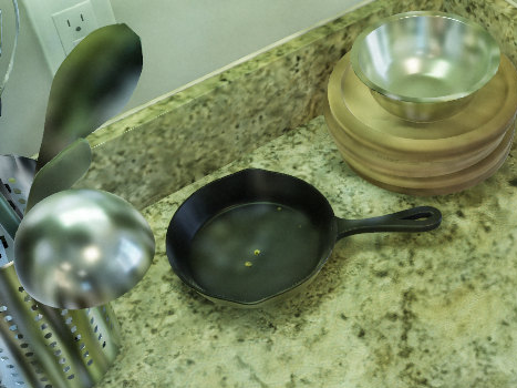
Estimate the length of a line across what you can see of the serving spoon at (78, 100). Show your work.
Physical size ~ 4.9 cm
Endpoints: (54, 76), (102, 124)
Size in the image = sqrt((102 - 54)**2 + (124 - 76)**2) = 68 px
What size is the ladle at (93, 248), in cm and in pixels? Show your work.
Physical size ~ 8.4 cm
Endpoints: (13, 248), (154, 248)
Size in the image = 154 - 13 = 141 px
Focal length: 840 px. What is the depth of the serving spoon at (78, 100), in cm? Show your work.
Depth = focal length * physical size / size in the image = 840 * 4.9 / 68 = 60.5 cm
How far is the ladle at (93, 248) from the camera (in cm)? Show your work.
Depth = focal length * physical size / size in the image = 840 * 8.4 / 141 = 50.0 cm
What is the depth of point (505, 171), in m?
0.862
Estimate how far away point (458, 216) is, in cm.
82.3
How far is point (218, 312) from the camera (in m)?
0.758
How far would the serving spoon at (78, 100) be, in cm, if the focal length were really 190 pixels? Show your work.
Depth = focal length * physical size / size in the image = 190 * 4.9 / 68 = 13.7 cm
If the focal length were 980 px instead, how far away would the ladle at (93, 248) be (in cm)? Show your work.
Depth = focal length * physical size / size in the image = 980 * 8.4 / 141 = 58.4 cm
